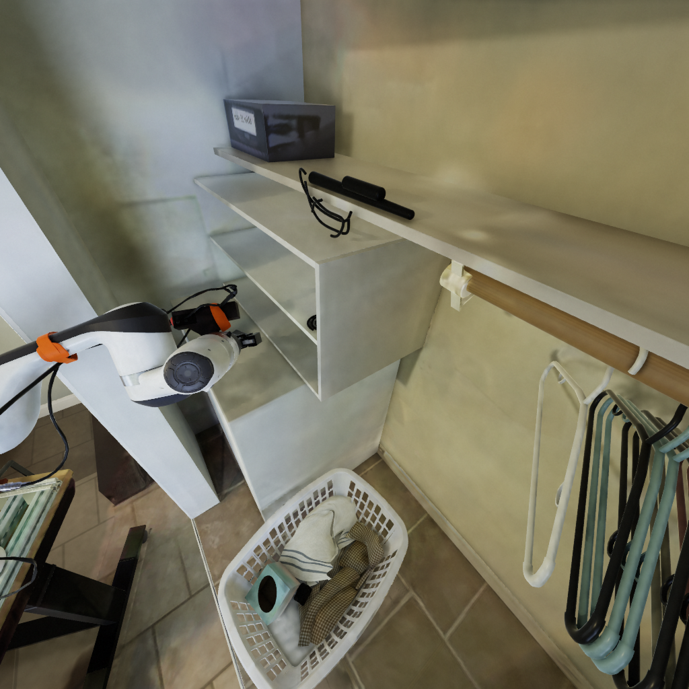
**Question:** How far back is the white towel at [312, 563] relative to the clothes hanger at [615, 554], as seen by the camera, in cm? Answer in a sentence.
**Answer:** The white towel at [312, 563] is more remote from the camera than the clothes hanger at [615, 554] by 77.9 centimeters.

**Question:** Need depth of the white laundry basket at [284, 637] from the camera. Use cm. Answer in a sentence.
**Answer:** The camera is separated from the white laundry basket at [284, 637] by 97.6 centimeters.

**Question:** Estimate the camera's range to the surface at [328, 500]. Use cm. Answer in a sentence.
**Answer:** The camera's distance to the surface at [328, 500] comes out to 119.1 centimeters.

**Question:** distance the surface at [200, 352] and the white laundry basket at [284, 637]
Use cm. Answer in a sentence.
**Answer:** The 3D distance between the surface at [200, 352] and the white laundry basket at [284, 637] comes to 112.2 centimeters.

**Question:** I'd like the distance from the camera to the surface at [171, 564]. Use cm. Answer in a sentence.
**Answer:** The camera is separated from the surface at [171, 564] by 141.9 centimeters.

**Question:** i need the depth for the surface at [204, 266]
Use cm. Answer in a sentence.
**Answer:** The photo places the surface at [204, 266] at a depth of 107.1 centimeters.

